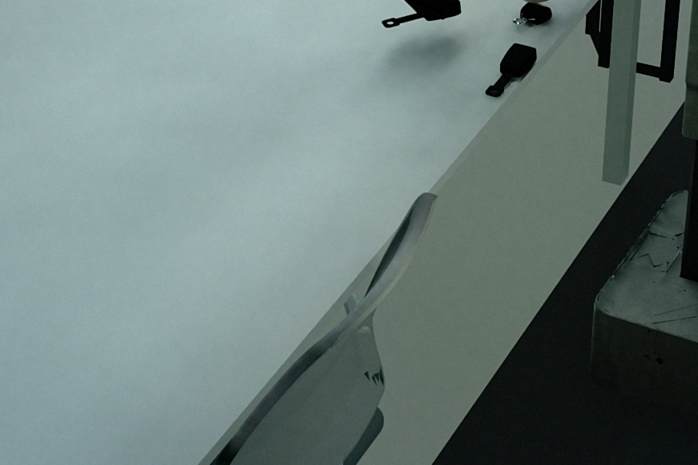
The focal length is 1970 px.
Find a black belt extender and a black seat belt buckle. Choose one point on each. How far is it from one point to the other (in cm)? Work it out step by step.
Black belt extender: at (535, 16), depth ≈ 392.8 cm
Black seat belt buckle: at (510, 64), depth ≈ 376.1 cm
Difference across the image ≈ 11.9 cm
Depth difference = 392.8 - 376.1 = 16.7 cm
Total distance = √(difference across the image² + depth difference²) = √(11.9² + 16.7²) = 20.5 cm
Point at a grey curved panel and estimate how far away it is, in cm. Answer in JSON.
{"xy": [332, 373], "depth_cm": 321.4}
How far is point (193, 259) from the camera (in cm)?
327.0
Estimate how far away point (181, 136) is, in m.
3.590
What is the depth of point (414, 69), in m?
3.795
